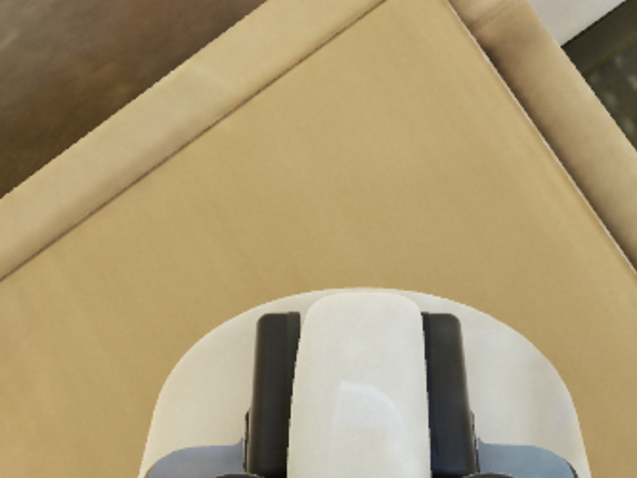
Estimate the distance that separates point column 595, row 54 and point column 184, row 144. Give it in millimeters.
About 714 mm
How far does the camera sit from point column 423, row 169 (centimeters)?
About 31.6 cm
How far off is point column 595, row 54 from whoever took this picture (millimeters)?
About 989 mm
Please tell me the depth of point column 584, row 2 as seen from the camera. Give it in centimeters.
About 85.7 cm
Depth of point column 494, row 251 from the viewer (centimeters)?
About 30.9 cm
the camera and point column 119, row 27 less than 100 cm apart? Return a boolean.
True
